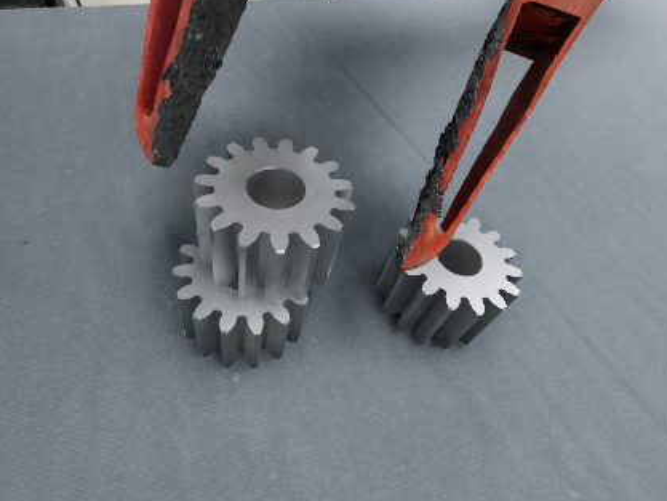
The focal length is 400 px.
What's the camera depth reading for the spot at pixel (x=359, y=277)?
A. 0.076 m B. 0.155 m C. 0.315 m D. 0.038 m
B
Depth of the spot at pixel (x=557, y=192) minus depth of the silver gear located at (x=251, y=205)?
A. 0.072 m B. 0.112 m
B
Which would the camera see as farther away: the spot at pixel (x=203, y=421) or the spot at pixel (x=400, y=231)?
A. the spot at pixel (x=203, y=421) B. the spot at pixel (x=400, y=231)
B
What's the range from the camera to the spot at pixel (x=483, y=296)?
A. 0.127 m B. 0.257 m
A
